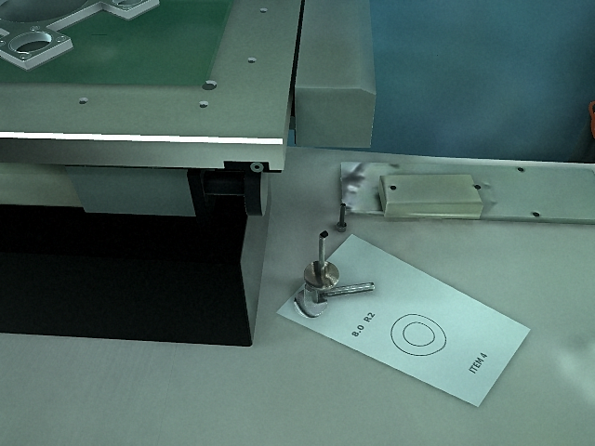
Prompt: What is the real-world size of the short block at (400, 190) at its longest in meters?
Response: 0.110

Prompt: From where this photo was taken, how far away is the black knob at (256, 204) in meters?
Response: 0.382

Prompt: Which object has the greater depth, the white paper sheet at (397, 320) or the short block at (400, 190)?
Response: short block

